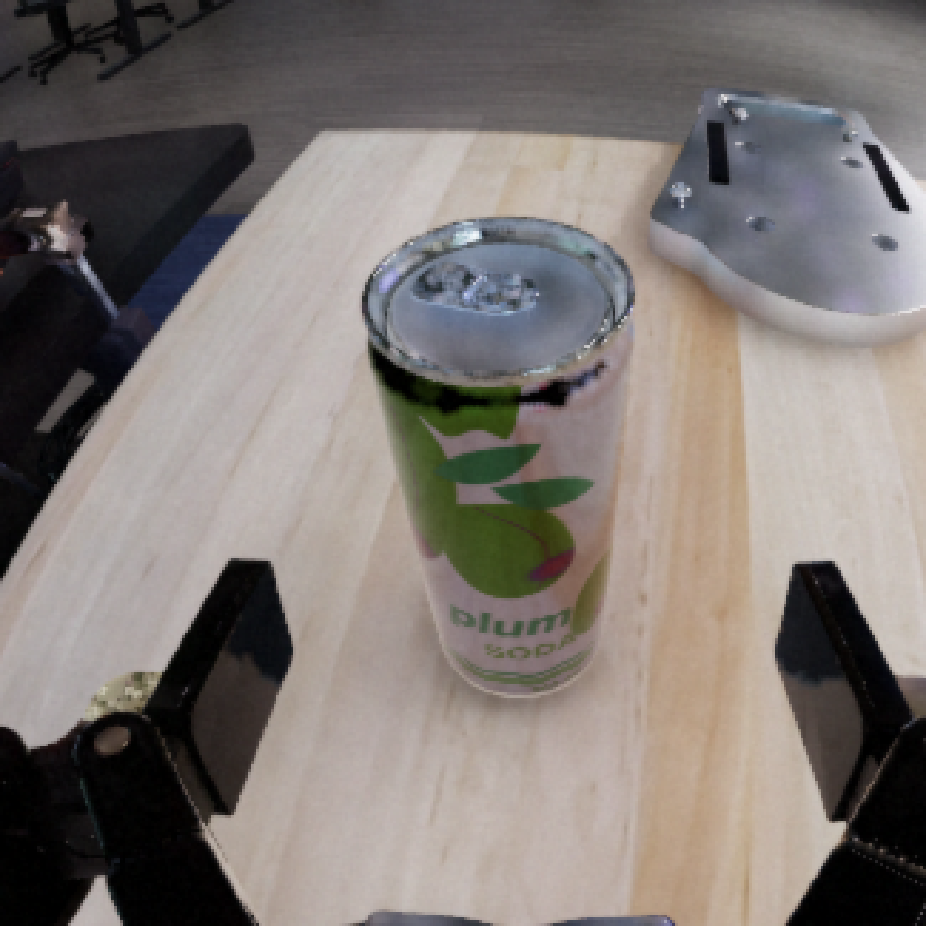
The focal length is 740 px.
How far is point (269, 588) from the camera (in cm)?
11.2
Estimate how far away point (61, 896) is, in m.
0.072
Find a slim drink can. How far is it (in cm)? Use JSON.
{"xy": [502, 320], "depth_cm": 13.3}
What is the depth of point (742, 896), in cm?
17.7
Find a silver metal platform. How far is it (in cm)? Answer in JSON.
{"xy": [833, 232], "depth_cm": 36.5}
